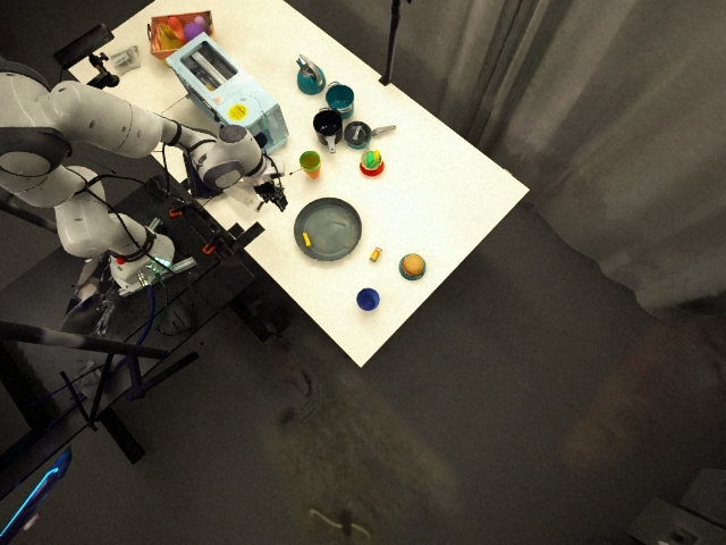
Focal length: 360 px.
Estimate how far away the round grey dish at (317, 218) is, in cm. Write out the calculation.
Physical span ~ 24.9 cm
Opposite edges: (294, 229), (361, 229)
Span in the image = 361 - 294 = 67 px
Depth = focal length * physical span / span in the image = 360 * 24.9 / 67 = 133.8 cm
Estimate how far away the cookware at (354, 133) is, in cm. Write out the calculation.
Physical span ~ 10.9 cm
Opposite edges: (343, 133), (371, 133)
Span in the image = 371 - 343 = 28 px
Depth = focal length * physical span / span in the image = 360 * 10.9 / 28 = 140.1 cm
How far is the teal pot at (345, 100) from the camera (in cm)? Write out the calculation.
Physical span ~ 13.1 cm
Opposite edges: (327, 87), (353, 109)
Span in the image = sqrt((353 - 327)**2 + (109 - 87)**2) = 34 px
Depth = focal length * physical span / span in the image = 360 * 13.1 / 34 = 138.7 cm
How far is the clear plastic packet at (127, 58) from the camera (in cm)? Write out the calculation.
Physical span ~ 11.9 cm
Opposite edges: (113, 65), (139, 54)
Span in the image = sqrt((139 - 113)**2 + (65 - 54)**2) = 28 px
Depth = focal length * physical span / span in the image = 360 * 11.9 / 28 = 153.0 cm
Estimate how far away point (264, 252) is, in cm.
133.8
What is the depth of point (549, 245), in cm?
208.3
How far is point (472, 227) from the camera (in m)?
1.340
